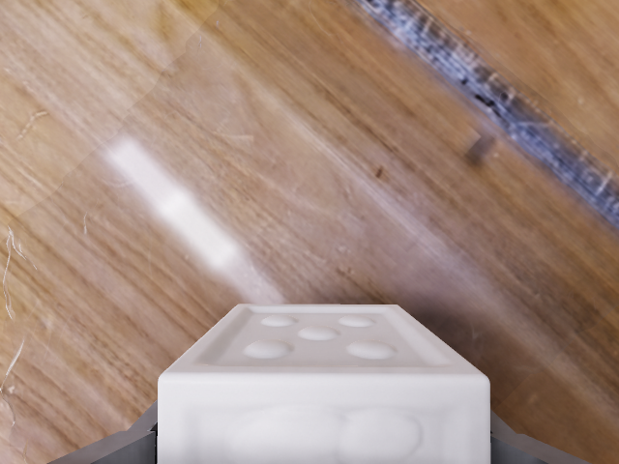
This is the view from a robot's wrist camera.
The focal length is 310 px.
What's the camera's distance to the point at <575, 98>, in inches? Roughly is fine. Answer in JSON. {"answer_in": 6}
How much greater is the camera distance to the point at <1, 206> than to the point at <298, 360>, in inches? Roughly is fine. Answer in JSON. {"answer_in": 4}
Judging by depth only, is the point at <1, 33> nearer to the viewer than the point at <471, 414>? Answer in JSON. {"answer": false}
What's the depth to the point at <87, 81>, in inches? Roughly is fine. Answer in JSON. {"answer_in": 6}
